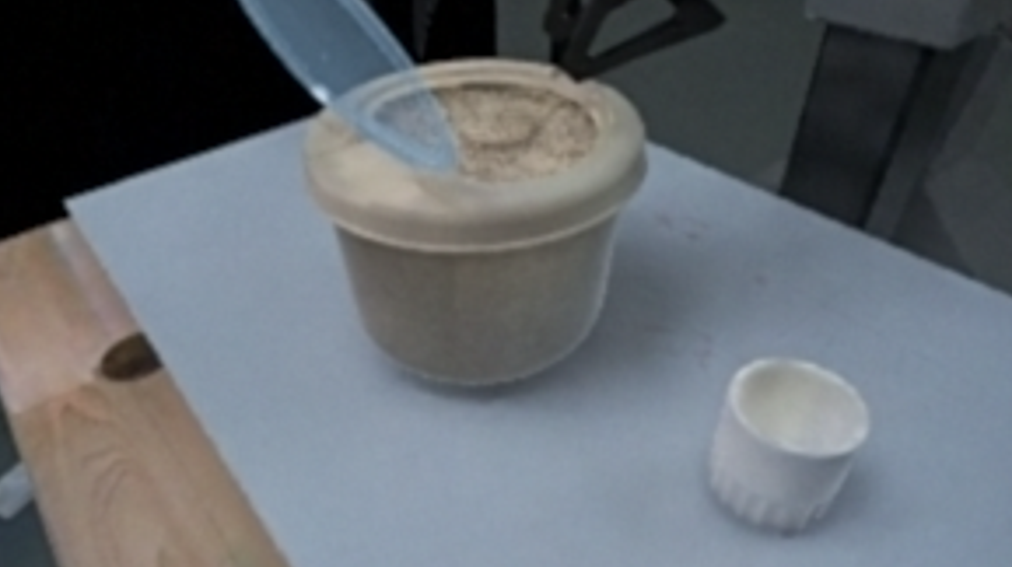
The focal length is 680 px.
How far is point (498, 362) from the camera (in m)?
0.41
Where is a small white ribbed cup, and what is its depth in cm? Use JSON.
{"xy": [772, 449], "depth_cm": 31.7}
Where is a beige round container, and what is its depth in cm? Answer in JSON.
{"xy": [397, 204], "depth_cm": 33.7}
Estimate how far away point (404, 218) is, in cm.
33.5
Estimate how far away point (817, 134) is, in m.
0.84
